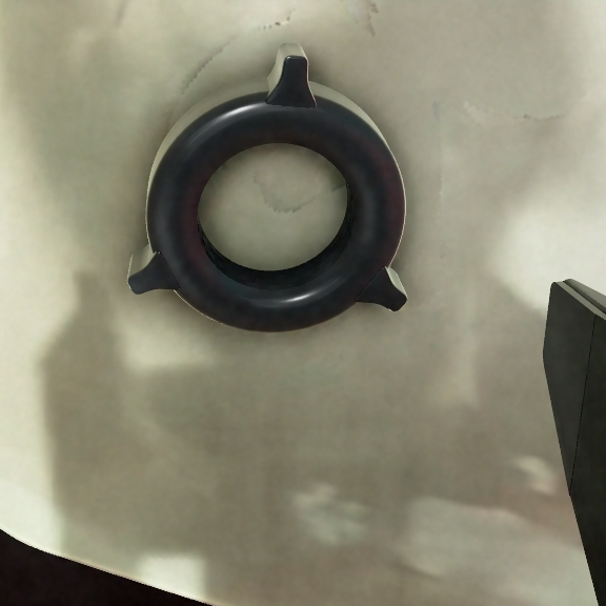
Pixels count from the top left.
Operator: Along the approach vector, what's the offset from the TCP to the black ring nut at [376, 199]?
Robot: Around 0.063m
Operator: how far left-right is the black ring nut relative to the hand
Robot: Right: 0.031m
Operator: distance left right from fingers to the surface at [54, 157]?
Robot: Left: 0.036m
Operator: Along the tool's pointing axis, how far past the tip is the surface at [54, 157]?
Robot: Around 0.076m
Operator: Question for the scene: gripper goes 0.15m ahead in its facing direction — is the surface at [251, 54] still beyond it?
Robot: No
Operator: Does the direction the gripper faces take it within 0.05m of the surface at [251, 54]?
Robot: Yes
